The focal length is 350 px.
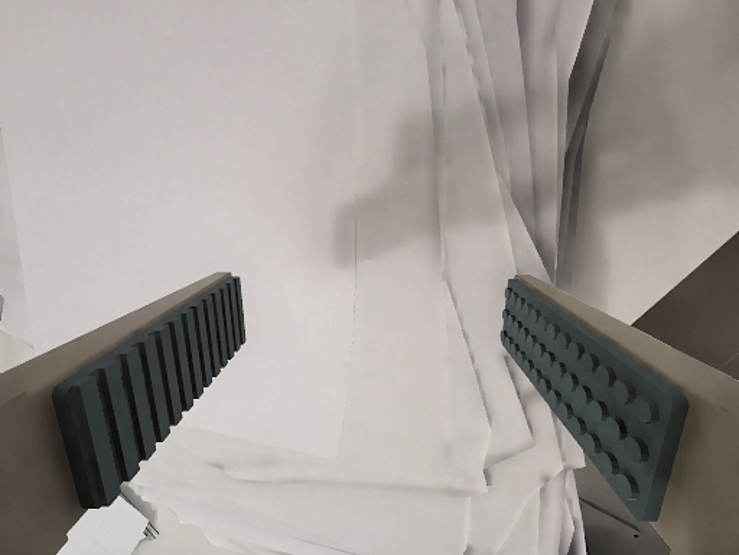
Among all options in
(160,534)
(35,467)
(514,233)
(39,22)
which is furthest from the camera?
(160,534)

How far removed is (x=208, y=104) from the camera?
0.133 meters

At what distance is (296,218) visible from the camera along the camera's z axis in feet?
0.432

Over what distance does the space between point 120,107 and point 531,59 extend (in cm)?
15.5

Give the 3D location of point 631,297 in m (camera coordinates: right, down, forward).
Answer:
(0.125, 0.009, 0.168)

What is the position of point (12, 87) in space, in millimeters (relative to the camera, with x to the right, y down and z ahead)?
(-149, -79, 146)

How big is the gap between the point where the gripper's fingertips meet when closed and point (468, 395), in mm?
59

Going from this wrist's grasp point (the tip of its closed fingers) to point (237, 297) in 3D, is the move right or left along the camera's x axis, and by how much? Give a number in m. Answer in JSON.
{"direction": "left", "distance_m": 0.036}

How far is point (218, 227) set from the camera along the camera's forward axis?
140 mm

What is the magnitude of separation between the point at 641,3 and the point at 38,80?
0.796 feet

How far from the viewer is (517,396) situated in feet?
0.427

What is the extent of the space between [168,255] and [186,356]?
0.322ft

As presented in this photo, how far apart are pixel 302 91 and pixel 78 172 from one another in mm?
103

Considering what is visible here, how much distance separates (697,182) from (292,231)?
170 mm

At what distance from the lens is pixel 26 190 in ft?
0.496

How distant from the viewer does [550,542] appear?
0.514 feet

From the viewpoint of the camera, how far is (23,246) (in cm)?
15.7

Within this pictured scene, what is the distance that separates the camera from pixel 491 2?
11.3 centimetres

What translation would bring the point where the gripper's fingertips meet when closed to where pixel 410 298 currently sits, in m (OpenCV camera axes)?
(0.014, 0.001, 0.021)

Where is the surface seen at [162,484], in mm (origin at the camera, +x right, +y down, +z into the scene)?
(-124, 124, 211)

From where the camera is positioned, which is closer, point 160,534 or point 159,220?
point 159,220

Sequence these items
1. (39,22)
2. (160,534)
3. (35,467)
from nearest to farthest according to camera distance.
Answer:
(35,467) < (39,22) < (160,534)

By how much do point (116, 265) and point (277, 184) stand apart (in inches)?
3.37

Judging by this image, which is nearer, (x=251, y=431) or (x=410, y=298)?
(x=410, y=298)

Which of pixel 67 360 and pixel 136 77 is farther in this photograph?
pixel 136 77

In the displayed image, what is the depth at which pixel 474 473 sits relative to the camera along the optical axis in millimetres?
145

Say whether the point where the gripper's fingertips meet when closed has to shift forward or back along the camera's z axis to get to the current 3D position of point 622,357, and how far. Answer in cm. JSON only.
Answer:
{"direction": "back", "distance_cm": 5.5}
